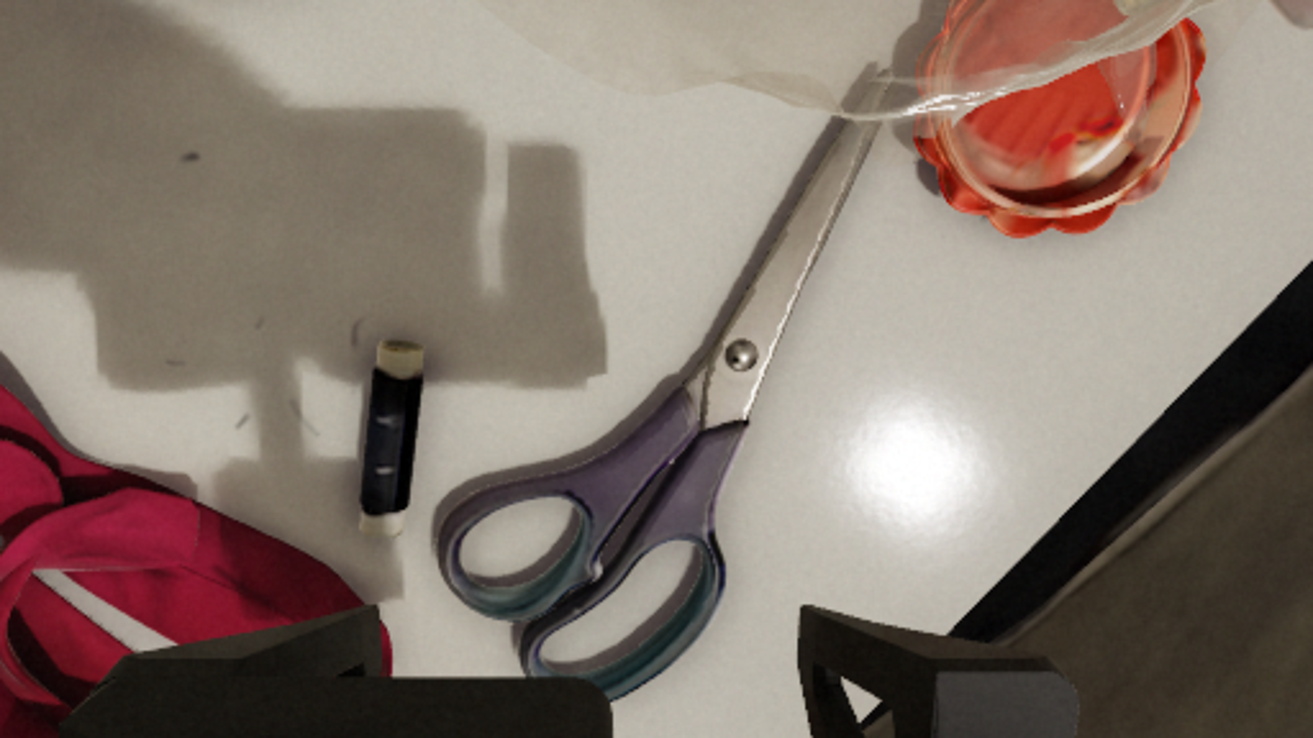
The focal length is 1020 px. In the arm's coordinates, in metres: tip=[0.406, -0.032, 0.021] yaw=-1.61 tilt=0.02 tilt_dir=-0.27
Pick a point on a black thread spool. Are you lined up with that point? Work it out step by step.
Black thread spool: pixel (396, 418)
Going straight down, the gripper lands at: (590, 480)
Offset right in the picture ≈ -0.059 m
Offset up in the picture ≈ 0.021 m
Picture right, in the arm's axes = (cos(yaw), sin(yaw)) = (cos(-1.61), sin(-1.61)) = (-0.039, -0.999)
Picture up, in the arm's axes = (-sin(yaw), cos(yaw)) = (0.999, -0.039)
Move = offset right × picture right + offset up × picture up = -0.059 × (-0.039, -0.999) + 0.021 × (0.999, -0.039) = (0.023, 0.058) m
Target = tip + move = (0.406, -0.032) + (0.023, 0.058) = (0.429, 0.026) m
Distance to move = √(0.023² + 0.058²) = 0.062 m
Lined up (within 0.02 m)? 0.062 ≥ 0.02, so no
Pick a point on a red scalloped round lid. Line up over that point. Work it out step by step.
Red scalloped round lid: pixel (1047, 167)
Going straight down, the gripper lands at: (590, 480)
Offset right in the picture ≈ 0.136 m
Offset up in the picture ≈ 0.095 m
Picture right, in the arm's axes = (cos(yaw), sin(yaw)) = (cos(-1.61), sin(-1.61)) = (-0.039, -0.999)
Picture up, in the arm's axes = (-sin(yaw), cos(yaw)) = (0.999, -0.039)
Move = offset right × picture right + offset up × picture up = 0.136 × (-0.039, -0.999) + 0.095 × (0.999, -0.039) = (0.090, -0.140) m
Target = tip + move = (0.406, -0.032) + (0.090, -0.140) = (0.496, -0.172) m
Distance to move = √(0.090² + (-0.140)²) = 0.166 m
Lined up before the move (within 0.02 m)? 0.166 ≥ 0.02, so no
